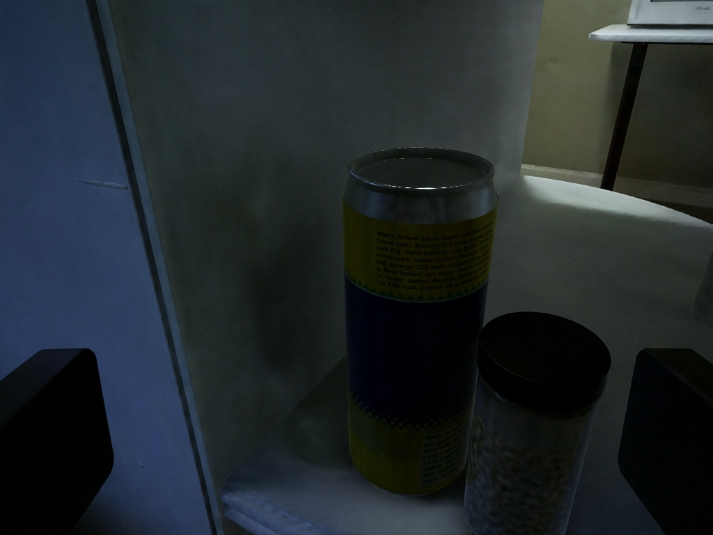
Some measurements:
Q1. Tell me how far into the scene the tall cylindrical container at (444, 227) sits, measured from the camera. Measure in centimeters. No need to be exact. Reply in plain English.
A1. The tall cylindrical container at (444, 227) is at a depth of 16 cm.

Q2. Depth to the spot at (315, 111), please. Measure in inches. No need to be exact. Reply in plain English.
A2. From the viewpoint of this photo, the spot at (315, 111) is 9 in away.

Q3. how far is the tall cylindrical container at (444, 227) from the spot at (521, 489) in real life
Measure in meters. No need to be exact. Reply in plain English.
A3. Taking depth into account, the spot at (521, 489) and the tall cylindrical container at (444, 227) are 0.10 m apart.

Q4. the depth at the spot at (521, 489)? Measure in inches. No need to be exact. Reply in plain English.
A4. From the viewpoint of this photo, the spot at (521, 489) is 7 in away.

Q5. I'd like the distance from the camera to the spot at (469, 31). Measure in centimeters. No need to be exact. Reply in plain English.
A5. The spot at (469, 31) is at a depth of 38 cm.

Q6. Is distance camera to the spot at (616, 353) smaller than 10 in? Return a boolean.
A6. False

